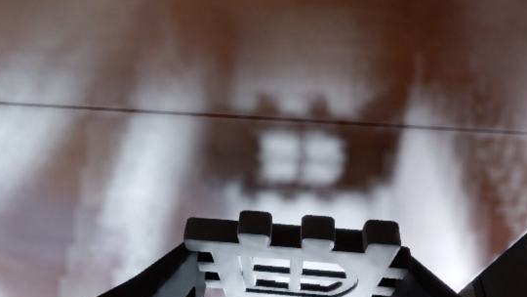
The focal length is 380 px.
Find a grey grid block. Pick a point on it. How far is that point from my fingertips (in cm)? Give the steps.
Where the fingertips would meet: at (297, 256), depth ≈ 11.1 cm
Grey grid block: at (373, 281), depth ≈ 9.7 cm
Forward = object depth - fingertip depth = 9.7 - 11.1 = -1.4 cm
Right of the fingertips ≈ 1.8 cm
Down from the fingertips ≈ 0.0 cm
Straight-line distance = √(forward² + right² + down²) = √((-1.4)² + 1.8² + 0.0²) = 2.3 cm
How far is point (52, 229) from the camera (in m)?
0.140
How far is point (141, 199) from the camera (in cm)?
11.7
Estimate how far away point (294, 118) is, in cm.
8.3
